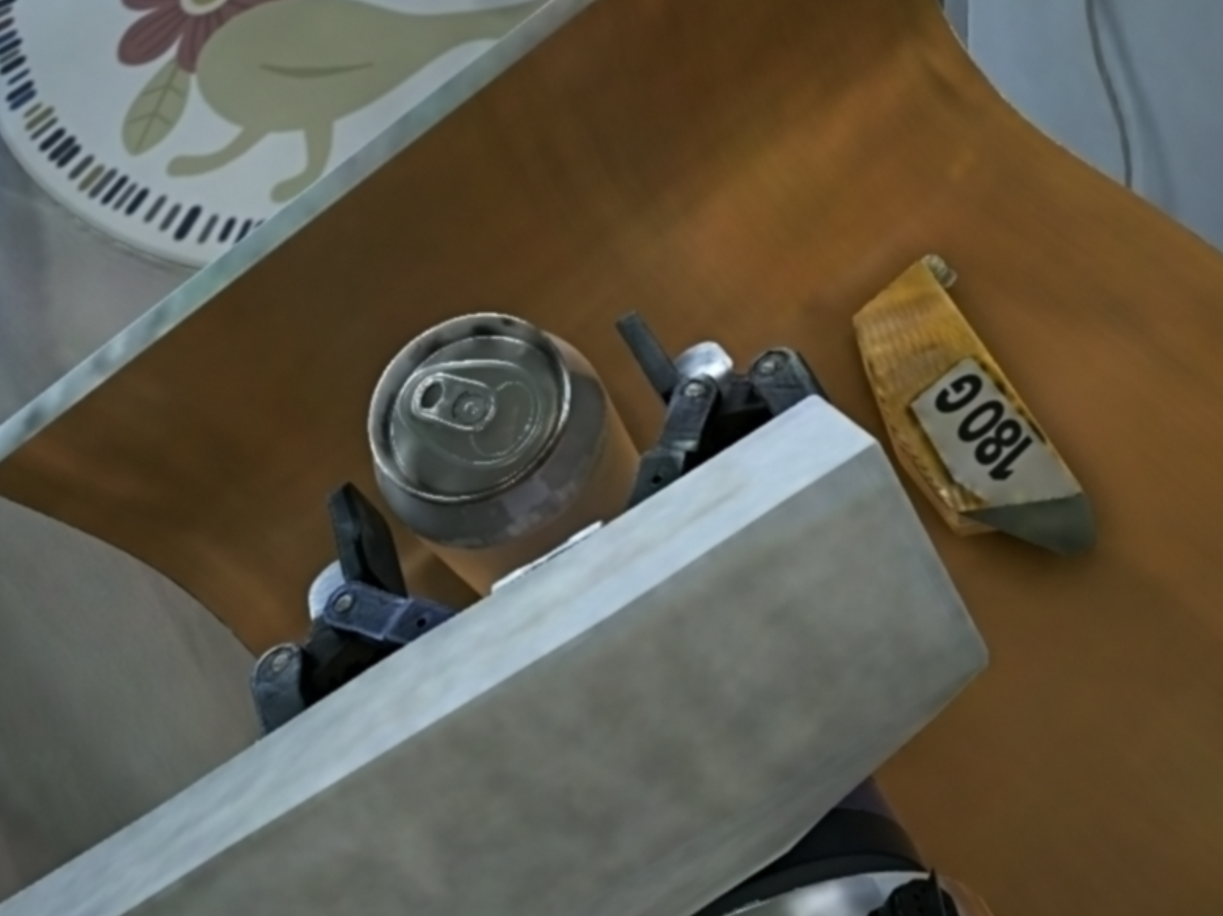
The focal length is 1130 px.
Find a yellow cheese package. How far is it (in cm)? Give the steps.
Position in the image: (945, 381)
Edge pixels: (882, 291), (1032, 543)
Size in pixels = sqrt((1032 - 882)**2 + (543 - 291)**2) = 293 px
Actual size ~ 9.3 cm
Distance from the camera = focal length * actual size / size in pixels = 1130 * 9.3 / 293 = 35.9 cm
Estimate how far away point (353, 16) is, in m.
1.407
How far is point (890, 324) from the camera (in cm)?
37.0
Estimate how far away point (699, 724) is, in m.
0.128
